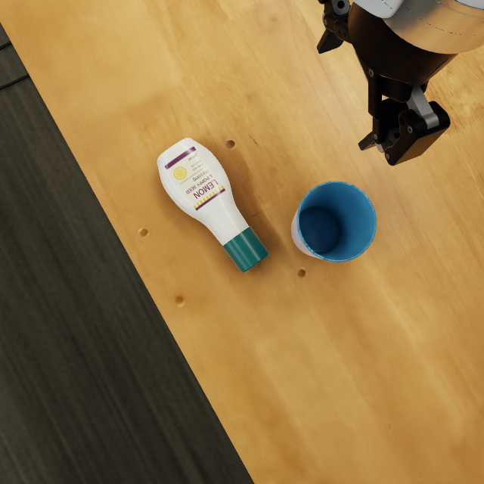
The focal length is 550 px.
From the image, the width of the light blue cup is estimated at 3.0 inches.
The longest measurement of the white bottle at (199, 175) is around 4.3 inches.
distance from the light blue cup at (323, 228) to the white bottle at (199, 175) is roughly 5.8 inches
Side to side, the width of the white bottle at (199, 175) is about 2.3 inches.
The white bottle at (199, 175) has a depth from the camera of 21.7 inches.
